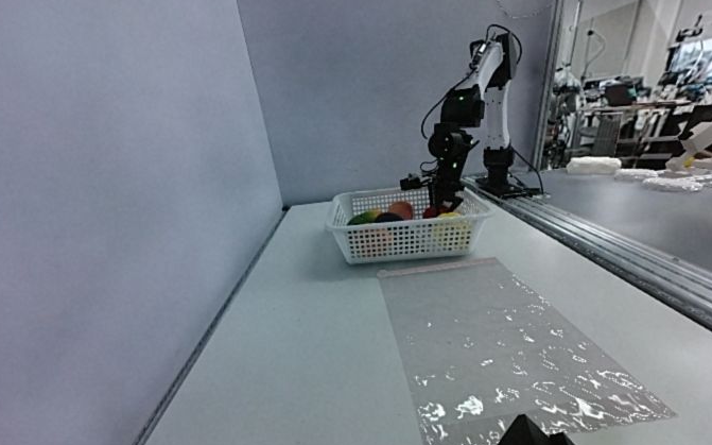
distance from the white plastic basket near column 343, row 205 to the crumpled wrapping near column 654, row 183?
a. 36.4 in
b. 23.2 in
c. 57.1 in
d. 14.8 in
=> a. 36.4 in
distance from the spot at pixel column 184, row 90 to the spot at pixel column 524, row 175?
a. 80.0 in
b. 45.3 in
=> b. 45.3 in
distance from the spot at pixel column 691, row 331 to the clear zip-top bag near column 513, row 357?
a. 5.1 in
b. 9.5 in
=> b. 9.5 in
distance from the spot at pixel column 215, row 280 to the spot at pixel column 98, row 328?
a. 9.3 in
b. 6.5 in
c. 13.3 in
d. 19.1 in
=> a. 9.3 in
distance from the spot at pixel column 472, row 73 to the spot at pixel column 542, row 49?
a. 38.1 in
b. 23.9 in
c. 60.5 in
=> b. 23.9 in
